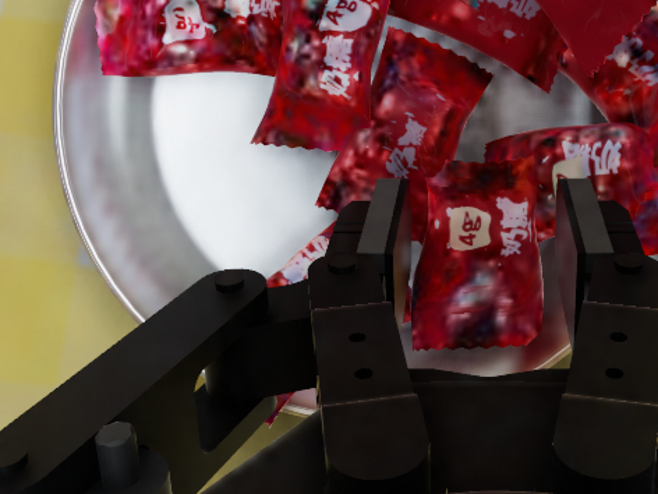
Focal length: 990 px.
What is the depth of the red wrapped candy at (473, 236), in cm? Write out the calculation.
Actual size ≈ 4.1 cm
Edges: (470, 162), (479, 345)
Size in the image = √((479 - 470)² + (345 - 162)²) = 183 px
Distance = focal length · actual size / size in the image = 990 · 4.1 / 183 = 22.2 cm
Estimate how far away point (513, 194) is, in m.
0.221
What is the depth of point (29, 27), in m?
0.225
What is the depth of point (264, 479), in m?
0.122
